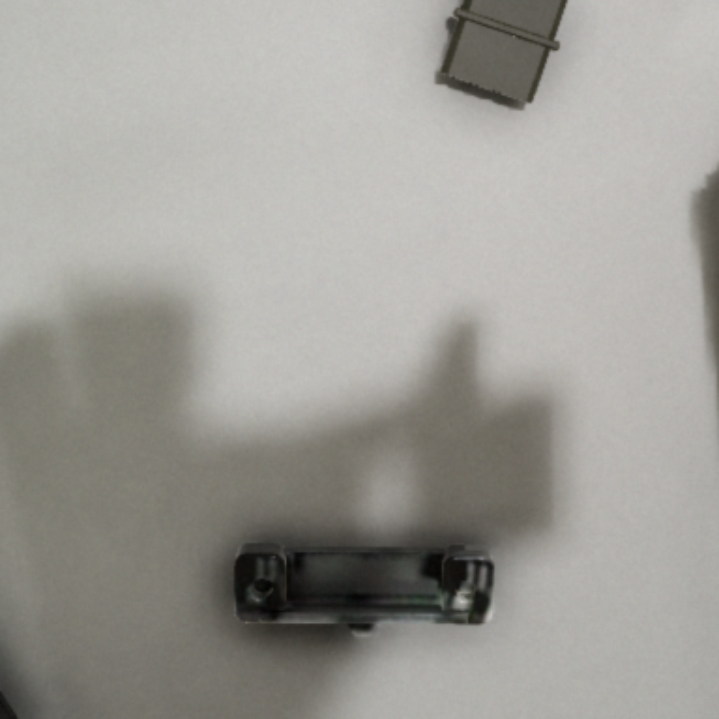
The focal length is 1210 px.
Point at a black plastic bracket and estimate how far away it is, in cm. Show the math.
Pixel: (343, 596)
Endpoints: (234, 589), (494, 591)
Size in pixels = sqrt((494 - 234)**2 + (591 - 589)**2) = 260 px
Real size ~ 6.0 cm
Depth = focal length * real size / size in pixels = 1210 * 6.0 / 260 = 27.9 cm
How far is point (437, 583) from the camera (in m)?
0.284
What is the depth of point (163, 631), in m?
0.291
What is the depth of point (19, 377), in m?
0.280
